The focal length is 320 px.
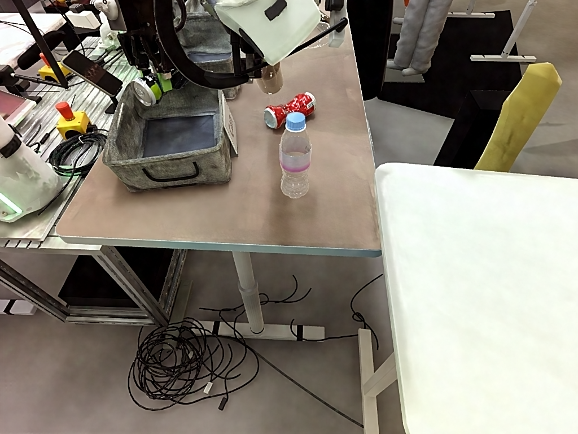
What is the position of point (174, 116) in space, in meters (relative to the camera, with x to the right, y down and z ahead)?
(-0.283, -0.248, 0.786)

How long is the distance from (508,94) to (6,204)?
6.227 feet

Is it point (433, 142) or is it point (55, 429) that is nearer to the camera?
point (55, 429)

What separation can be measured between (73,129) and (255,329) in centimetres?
89.6

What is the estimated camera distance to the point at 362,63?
1508mm

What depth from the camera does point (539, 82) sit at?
59.9 centimetres

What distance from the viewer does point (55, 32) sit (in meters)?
1.072

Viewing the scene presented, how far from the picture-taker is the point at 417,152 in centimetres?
202.4

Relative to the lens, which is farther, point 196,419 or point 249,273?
point 196,419

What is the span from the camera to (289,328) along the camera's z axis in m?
1.288

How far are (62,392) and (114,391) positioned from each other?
192mm

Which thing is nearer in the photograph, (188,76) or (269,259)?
(188,76)

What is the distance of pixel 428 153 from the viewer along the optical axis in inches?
79.44

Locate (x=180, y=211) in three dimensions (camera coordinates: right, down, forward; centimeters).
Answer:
(-20.8, -1.1, 60.7)

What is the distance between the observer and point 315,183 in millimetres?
653

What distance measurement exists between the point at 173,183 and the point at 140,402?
96.3 cm

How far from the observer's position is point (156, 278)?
1.227 meters
